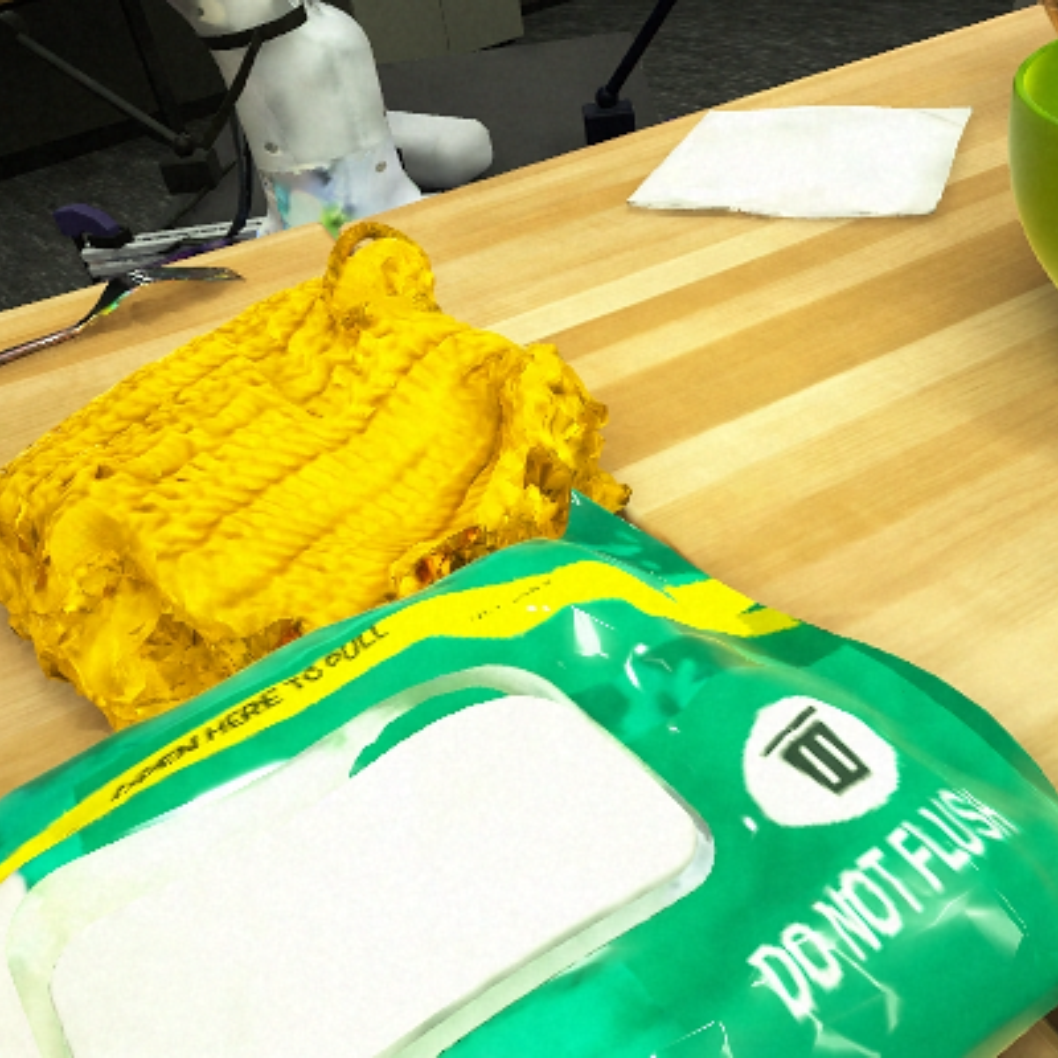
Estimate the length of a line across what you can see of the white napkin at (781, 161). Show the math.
Physical size ≈ 15.5 cm
Edge pixels: (663, 161), (951, 161)
Size in the image = 951 − 663 = 288 px
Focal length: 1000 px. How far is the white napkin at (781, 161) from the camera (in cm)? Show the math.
Distance from the camera = focal length × physical size / size in the image = 1000 × 15.5 / 288 = 53.8 cm
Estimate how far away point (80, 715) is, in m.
0.283
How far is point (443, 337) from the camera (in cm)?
34.1
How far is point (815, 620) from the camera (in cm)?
27.9
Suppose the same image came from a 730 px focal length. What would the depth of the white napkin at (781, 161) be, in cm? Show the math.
Distance from the camera = focal length × physical size / size in the image = 730 × 15.5 / 288 = 39.3 cm
